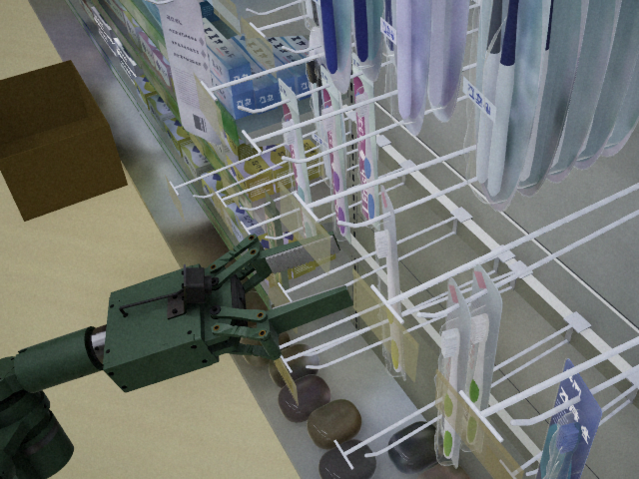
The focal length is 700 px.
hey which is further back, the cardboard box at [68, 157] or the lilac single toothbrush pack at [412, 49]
cardboard box

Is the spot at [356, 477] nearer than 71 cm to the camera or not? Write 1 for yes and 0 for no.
0

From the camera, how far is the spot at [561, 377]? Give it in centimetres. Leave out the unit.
42

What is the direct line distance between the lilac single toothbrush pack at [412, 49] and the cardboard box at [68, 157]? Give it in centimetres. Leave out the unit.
186

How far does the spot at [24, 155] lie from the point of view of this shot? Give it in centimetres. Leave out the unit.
206

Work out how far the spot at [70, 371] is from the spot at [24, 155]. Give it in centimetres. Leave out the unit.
160

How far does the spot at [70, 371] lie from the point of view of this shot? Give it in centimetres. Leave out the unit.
64

